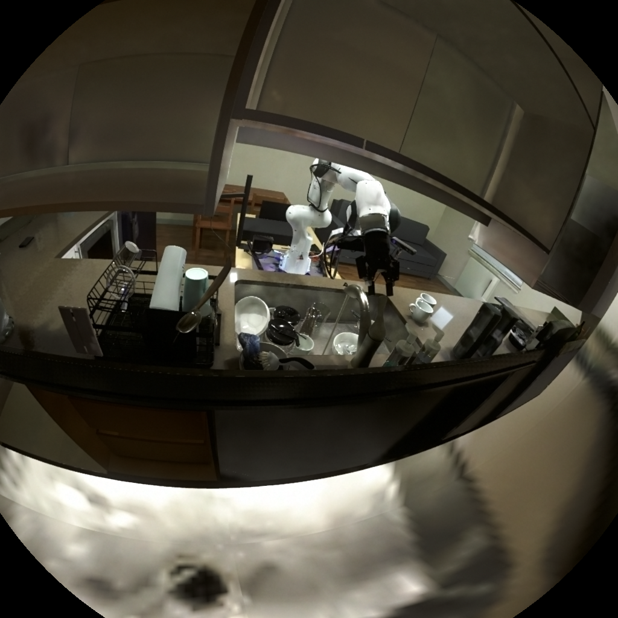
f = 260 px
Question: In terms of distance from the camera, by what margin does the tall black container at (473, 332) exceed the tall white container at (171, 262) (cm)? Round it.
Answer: 24

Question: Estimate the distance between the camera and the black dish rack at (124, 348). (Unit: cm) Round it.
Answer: 54

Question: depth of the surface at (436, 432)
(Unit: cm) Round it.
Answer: 132

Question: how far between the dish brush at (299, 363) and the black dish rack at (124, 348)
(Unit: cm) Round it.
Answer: 47

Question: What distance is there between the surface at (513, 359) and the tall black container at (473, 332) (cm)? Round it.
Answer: 37

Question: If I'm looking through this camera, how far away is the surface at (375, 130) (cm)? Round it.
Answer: 53

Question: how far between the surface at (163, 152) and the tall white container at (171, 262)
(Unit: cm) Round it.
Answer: 30

